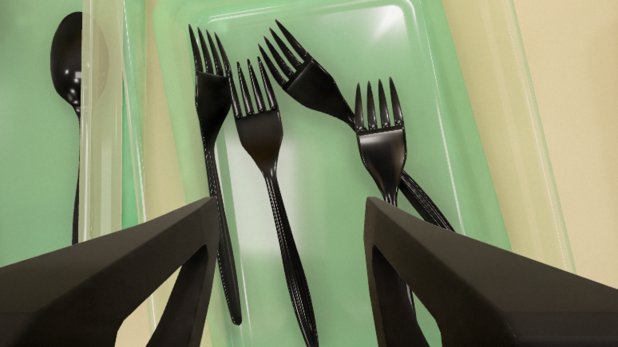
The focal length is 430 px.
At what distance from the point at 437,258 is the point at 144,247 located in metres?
0.046

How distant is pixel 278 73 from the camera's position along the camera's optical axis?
214mm

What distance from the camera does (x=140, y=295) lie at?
0.069 m

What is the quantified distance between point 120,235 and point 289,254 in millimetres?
132

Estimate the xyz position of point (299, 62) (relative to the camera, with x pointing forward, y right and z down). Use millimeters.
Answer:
(206, -5, -54)

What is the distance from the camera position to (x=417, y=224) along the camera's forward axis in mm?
84

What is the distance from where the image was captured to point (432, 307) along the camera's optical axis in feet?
0.215

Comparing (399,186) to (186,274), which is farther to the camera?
(399,186)

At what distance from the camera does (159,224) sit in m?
0.084

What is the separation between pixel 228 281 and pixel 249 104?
3.46 inches

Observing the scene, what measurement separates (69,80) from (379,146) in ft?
0.520

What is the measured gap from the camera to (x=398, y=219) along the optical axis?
89 mm

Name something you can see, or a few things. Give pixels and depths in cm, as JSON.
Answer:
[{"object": "black fork", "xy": [307, 92], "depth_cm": 21.2}]

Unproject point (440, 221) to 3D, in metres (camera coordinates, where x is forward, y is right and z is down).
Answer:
(0.206, 0.062, 0.023)

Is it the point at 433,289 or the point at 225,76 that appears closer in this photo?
the point at 433,289

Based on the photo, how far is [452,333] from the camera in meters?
0.058

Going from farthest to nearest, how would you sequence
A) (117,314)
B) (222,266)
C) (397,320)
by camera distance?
(222,266)
(397,320)
(117,314)

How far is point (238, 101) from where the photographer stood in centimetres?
21.8
